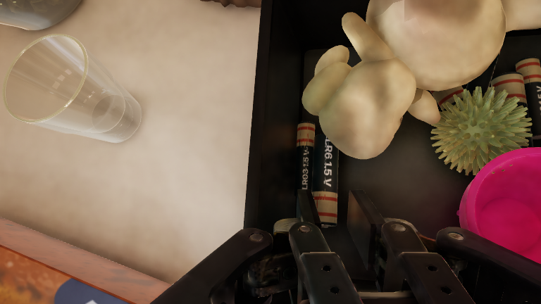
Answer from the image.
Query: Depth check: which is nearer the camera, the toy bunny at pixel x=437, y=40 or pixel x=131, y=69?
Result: the toy bunny at pixel x=437, y=40
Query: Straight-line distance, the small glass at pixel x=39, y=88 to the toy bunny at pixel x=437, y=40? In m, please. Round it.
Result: 0.21 meters
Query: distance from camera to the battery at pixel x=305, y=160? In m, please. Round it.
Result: 0.18 meters
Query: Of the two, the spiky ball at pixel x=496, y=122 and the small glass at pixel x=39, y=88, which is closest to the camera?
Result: the spiky ball
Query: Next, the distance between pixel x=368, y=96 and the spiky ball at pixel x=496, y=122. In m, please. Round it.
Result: 0.07 meters
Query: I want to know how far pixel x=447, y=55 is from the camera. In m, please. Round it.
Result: 0.13 meters
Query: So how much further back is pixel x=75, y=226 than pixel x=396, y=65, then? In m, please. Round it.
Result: 0.08 meters
